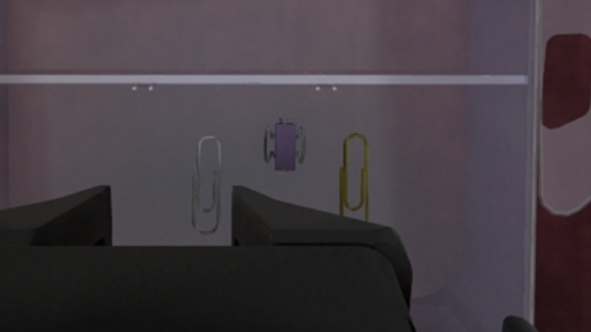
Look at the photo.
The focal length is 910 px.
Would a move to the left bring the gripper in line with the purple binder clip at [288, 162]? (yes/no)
No.
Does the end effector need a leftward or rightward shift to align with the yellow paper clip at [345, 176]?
Right.
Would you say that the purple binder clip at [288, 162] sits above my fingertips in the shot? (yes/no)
Yes.
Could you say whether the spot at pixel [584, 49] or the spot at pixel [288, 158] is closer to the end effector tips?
The spot at pixel [288, 158].
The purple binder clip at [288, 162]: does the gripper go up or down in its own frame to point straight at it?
Down.
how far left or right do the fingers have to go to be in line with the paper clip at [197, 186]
0.6cm to the right.
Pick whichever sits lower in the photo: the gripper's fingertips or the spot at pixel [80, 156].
The gripper's fingertips.
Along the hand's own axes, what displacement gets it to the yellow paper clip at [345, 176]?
4.8cm to the right / 1.6cm down / 5.1cm forward.
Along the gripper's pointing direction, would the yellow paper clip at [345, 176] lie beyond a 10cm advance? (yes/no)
No.
